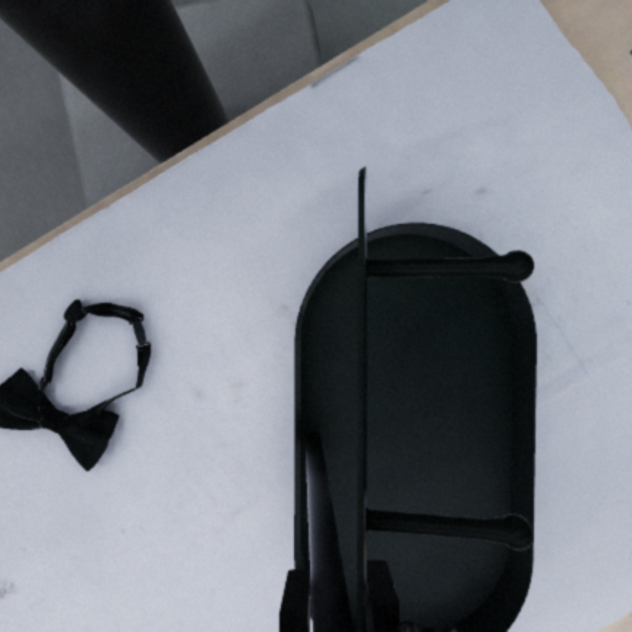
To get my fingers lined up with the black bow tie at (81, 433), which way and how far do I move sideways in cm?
left by 19.4 cm

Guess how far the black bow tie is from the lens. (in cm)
30.4 cm

